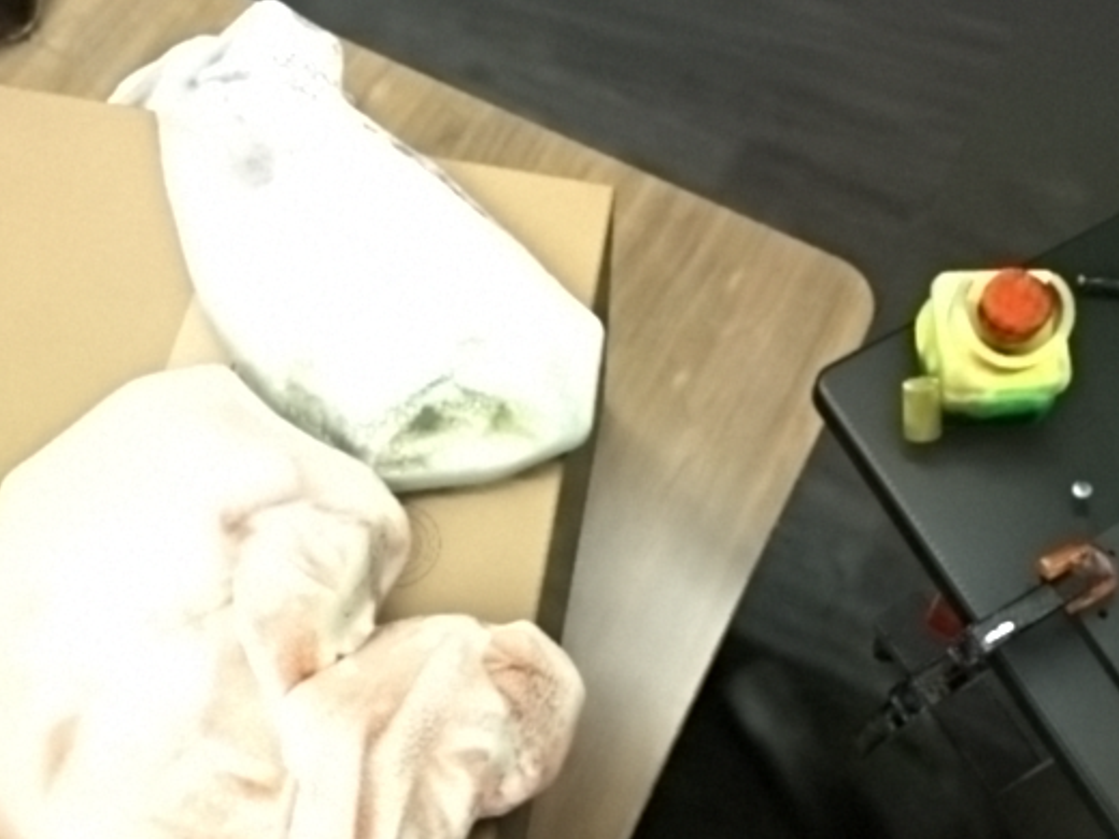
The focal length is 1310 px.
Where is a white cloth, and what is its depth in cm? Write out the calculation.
Pixel: (369, 302)
Opposite edges: (245, 382), (458, 185)
Span in the image = sqrt((458 - 245)**2 + (382 - 185)**2) = 290 px
True span ~ 15.3 cm
Distance from the camera = focal length * true span / span in the image = 1310 * 15.3 / 290 = 69.1 cm
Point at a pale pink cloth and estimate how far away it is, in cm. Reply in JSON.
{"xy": [132, 674], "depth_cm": 53.6}
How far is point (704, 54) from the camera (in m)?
2.05
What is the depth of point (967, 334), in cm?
71.1
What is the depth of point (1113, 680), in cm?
71.7
